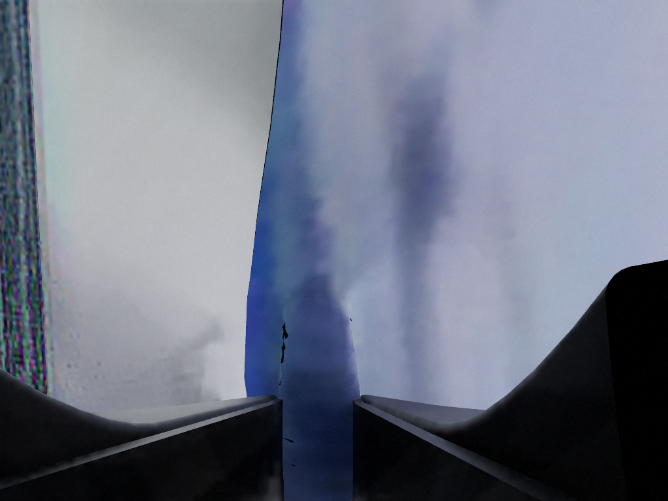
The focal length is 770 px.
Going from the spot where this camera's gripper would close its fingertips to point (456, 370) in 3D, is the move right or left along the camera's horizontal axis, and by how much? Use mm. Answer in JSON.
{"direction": "right", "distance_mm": 22}

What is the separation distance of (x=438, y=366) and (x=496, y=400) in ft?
0.048

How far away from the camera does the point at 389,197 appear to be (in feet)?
0.374

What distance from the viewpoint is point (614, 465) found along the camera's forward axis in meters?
0.017

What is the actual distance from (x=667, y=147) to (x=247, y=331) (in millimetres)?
85

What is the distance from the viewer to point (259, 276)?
104 millimetres

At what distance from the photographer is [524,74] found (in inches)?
4.99

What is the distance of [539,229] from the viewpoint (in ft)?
0.422

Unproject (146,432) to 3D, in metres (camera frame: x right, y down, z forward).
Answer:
(-0.009, 0.009, 0.037)

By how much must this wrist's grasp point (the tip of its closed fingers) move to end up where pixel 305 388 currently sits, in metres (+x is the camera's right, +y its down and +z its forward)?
(-0.001, -0.007, -0.011)

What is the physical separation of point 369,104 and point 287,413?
4.9 centimetres

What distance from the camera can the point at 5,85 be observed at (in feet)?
0.671

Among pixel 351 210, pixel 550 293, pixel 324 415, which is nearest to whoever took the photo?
pixel 324 415

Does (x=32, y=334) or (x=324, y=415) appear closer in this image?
(x=324, y=415)

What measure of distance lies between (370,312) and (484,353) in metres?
0.027

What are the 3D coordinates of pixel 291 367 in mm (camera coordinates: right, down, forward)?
(-5, 14, 93)

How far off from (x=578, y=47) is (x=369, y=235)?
0.173 ft

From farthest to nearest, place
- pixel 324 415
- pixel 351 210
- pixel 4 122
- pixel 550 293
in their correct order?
pixel 4 122 → pixel 550 293 → pixel 351 210 → pixel 324 415

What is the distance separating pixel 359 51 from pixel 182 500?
8.7 cm

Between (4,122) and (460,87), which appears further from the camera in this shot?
(4,122)

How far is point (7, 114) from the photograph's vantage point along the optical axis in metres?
0.206

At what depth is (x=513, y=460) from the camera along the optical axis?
0.025 metres

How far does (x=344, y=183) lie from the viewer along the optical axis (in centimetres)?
11.1

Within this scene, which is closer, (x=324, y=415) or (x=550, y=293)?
(x=324, y=415)

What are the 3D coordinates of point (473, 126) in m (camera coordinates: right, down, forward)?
(0.022, -0.020, 0.124)

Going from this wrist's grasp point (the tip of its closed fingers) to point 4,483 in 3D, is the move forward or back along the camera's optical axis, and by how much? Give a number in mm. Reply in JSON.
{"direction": "back", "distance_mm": 80}

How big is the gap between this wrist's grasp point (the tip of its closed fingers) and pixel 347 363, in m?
0.013
